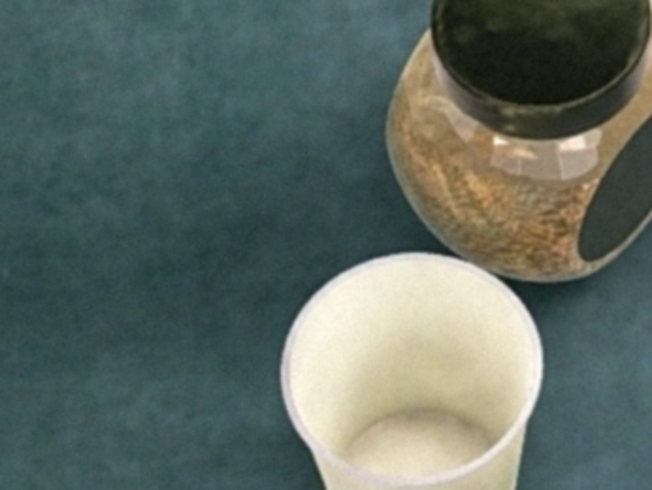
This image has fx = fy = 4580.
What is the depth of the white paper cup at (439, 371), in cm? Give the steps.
Actual size ≈ 7.4 cm
Endpoints: (280, 371), (542, 371)
Size in the image = 542 - 280 = 262 px
Depth = focal length × actual size / size in the image = 4580 × 7.4 / 262 = 129.4 cm
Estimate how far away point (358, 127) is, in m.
1.427
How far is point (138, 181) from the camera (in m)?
1.416
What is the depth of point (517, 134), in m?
1.327
